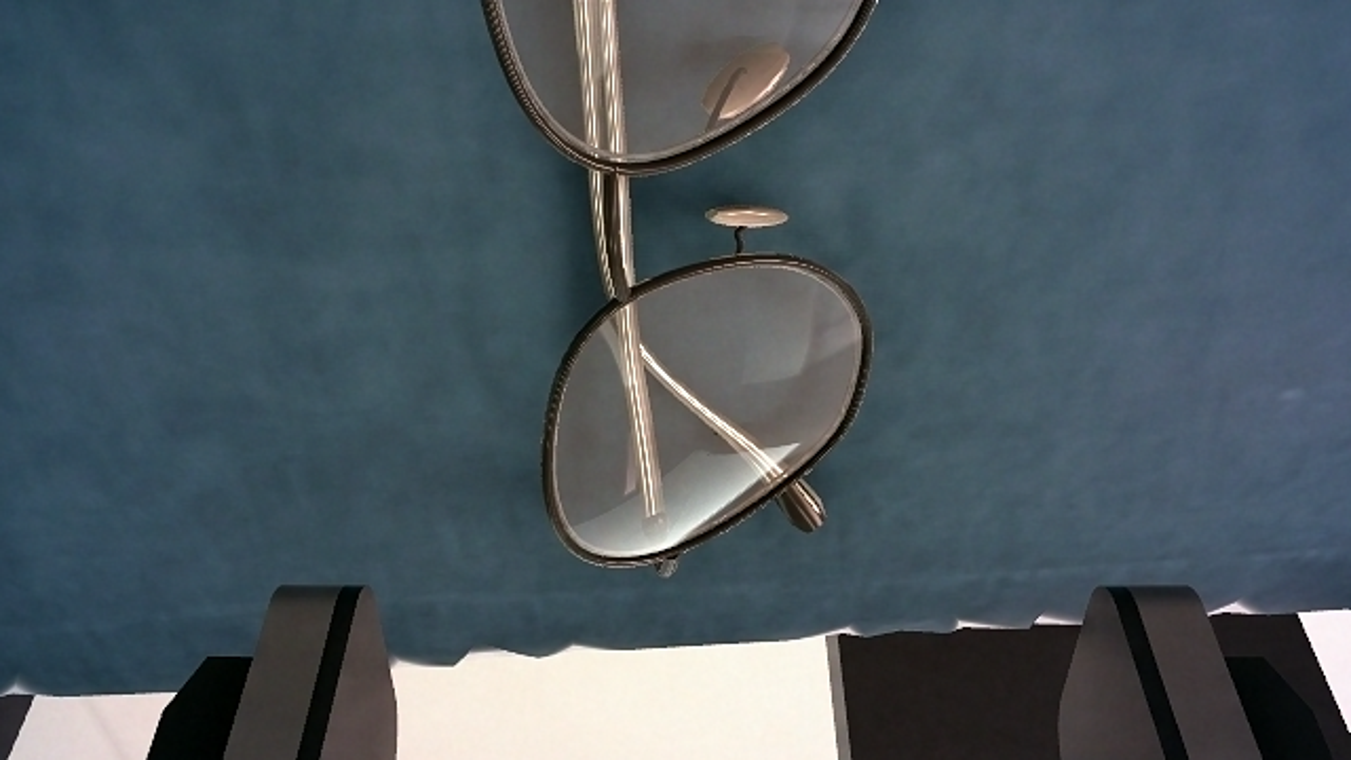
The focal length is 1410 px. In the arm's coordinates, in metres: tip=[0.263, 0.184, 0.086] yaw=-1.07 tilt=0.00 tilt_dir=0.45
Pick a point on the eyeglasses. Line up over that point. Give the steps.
Eyeglasses: pixel (716, 355)
Where the gripper would land: (710, 119)
Offset right in the picture: about 0.000 m
Offset up in the picture: about -0.024 m
Picture right, in the arm's axes = (cos(yaw), sin(yaw)) = (cos(-1.07), sin(-1.07)) = (0.480, -0.877)
Picture up, in the arm's axes = (-sin(yaw), cos(yaw)) = (0.877, 0.480)
Move = offset right * picture right + offset up * picture up = 0.000 * (0.480, -0.877) + (-0.024) * (0.877, 0.480) = (-0.021, -0.012) m
Goal = tip + move = (0.263, 0.184) + (-0.021, -0.012) = (0.242, 0.172) m
Length of the move = sqrt((-0.021)^2 + (-0.012)^2) = 0.024 m
Lined up to begin with (within 0.02 m)? 0.024 >= 0.02, so no
